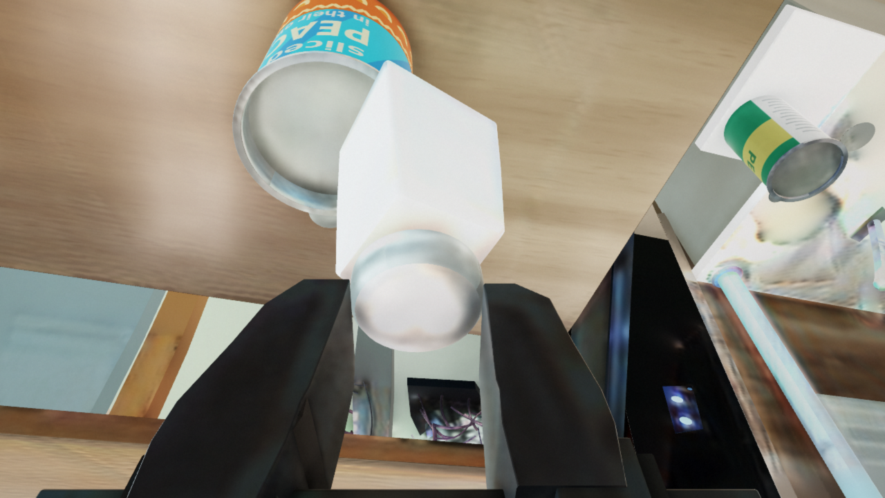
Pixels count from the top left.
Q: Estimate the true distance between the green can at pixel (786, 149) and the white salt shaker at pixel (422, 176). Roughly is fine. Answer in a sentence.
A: The estimated distance from the white salt shaker at pixel (422, 176) to the green can at pixel (786, 149) is 41 centimetres.
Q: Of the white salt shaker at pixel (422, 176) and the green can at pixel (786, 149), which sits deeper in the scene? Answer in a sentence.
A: For the white salt shaker at pixel (422, 176) versus the green can at pixel (786, 149), the deeper object is the green can.
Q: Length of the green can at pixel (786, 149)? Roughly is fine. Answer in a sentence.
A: Measured along its longest side, the green can at pixel (786, 149) is about 10 centimetres.
